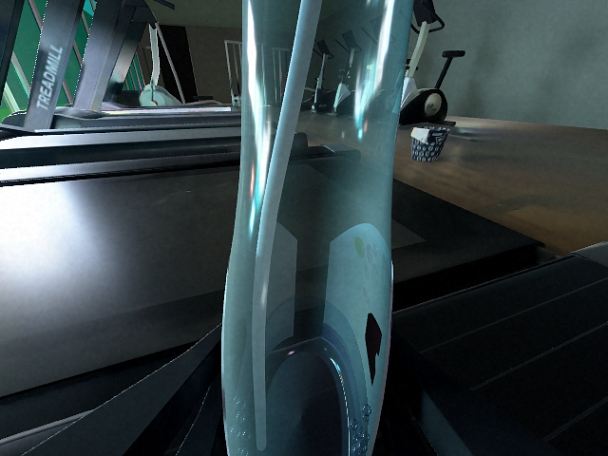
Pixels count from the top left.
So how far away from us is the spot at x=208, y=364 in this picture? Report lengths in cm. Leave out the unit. 6.9
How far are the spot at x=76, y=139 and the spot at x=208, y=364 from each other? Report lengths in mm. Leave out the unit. 1890
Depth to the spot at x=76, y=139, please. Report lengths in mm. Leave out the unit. 1397
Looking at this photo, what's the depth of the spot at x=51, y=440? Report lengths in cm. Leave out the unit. 4.3
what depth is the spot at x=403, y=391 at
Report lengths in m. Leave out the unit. 0.067
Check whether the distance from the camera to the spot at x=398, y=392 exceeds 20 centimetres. No.
